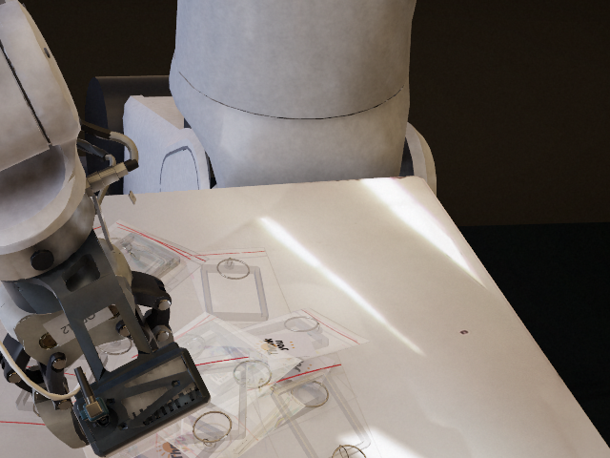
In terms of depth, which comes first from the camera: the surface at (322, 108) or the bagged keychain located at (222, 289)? The bagged keychain located at (222, 289).
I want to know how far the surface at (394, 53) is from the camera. 1.3 m.
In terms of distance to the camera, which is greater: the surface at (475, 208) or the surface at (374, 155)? The surface at (475, 208).
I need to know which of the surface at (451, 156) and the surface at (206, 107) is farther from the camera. The surface at (451, 156).
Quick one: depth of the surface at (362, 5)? 1.3 m.
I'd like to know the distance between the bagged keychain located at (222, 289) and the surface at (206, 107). 0.3 m.
